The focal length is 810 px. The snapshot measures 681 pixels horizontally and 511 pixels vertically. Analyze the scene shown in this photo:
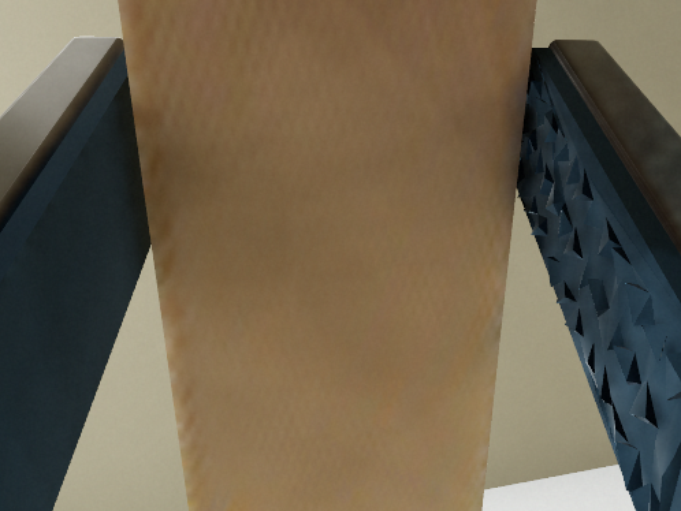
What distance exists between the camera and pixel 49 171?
63mm

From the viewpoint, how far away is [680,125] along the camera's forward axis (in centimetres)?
70.3

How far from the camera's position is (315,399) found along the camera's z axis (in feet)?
0.34

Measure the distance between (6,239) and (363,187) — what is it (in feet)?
0.13

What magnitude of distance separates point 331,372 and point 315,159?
3.0cm

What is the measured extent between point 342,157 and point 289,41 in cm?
1.4

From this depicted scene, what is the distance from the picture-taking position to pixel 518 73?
0.274 ft

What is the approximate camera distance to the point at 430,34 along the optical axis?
3.09 inches

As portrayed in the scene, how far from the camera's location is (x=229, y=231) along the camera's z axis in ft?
0.28

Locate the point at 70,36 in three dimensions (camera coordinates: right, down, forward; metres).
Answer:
(-0.334, -0.273, 0.997)

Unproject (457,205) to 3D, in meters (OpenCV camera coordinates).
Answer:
(0.013, -0.006, 0.091)

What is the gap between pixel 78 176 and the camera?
66 mm

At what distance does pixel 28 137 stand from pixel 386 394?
5.6cm

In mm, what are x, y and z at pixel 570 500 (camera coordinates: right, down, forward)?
(229, 240, 823)

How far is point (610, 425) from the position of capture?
2.55 inches

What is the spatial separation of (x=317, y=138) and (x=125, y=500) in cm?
123.0

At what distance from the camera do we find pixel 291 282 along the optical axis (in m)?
0.09
